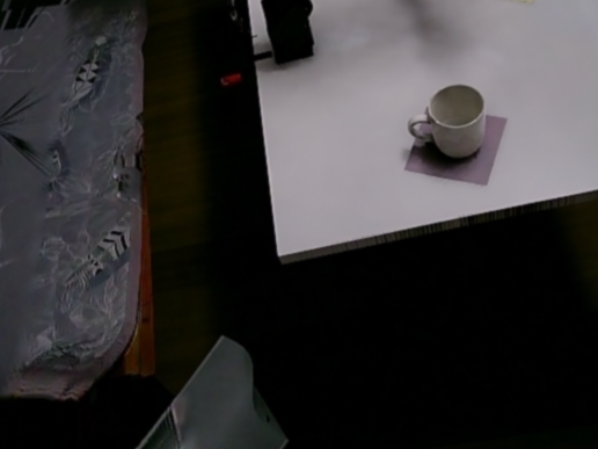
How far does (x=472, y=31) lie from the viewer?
1.300 m

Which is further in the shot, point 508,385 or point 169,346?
point 169,346

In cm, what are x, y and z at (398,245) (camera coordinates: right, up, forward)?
(23.5, -4.9, 196.7)

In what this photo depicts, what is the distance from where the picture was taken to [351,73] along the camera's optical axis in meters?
1.309

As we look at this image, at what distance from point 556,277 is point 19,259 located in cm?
115.2

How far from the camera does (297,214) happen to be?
119.4 cm

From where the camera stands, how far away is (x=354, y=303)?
56.33 inches

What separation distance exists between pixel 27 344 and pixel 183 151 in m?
0.901

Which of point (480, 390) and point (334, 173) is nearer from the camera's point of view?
point (334, 173)

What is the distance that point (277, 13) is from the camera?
1.248 m

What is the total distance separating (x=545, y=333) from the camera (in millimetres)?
1787

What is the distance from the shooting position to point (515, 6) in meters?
1.308

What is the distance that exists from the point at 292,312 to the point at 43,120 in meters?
0.724

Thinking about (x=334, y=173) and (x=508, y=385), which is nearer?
(x=334, y=173)

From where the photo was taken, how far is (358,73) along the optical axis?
1.306 metres

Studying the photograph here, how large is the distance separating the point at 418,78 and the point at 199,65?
1261 millimetres

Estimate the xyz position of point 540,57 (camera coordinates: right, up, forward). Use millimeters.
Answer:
(363, 252, 1246)
